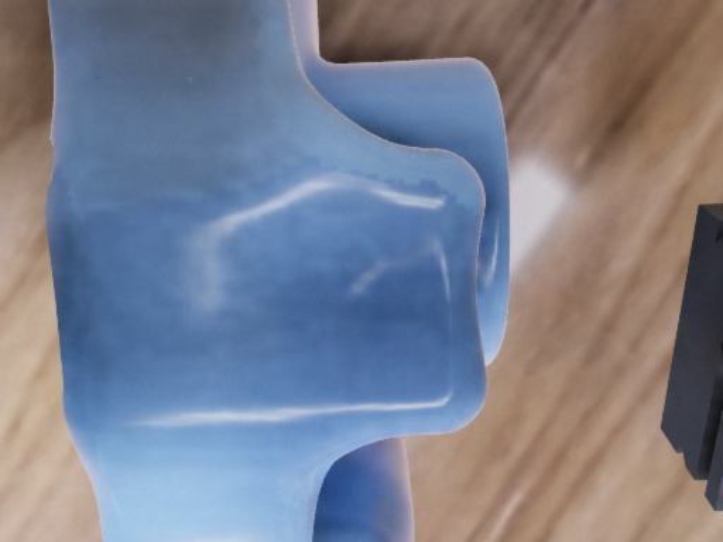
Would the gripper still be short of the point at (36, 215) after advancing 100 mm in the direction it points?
no

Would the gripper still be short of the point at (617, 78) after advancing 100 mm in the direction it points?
no

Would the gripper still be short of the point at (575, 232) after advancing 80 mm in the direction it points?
no

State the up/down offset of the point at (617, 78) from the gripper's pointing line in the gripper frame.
14 mm up

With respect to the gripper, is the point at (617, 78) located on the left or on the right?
right

